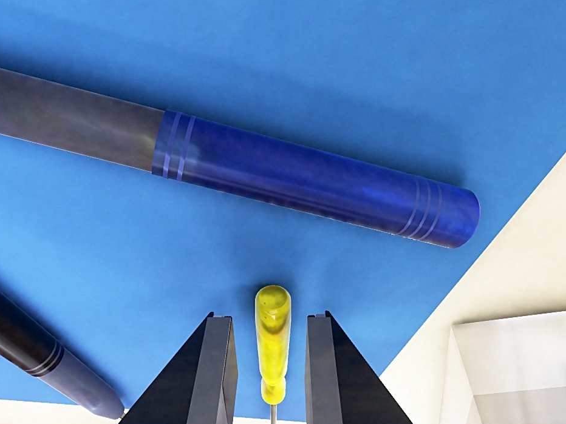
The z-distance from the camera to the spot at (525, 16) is 6.7 centimeters.
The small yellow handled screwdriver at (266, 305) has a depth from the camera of 11.0 centimeters.
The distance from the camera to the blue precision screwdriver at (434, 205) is 8.1 centimeters.
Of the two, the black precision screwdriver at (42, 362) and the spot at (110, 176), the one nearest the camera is the spot at (110, 176).
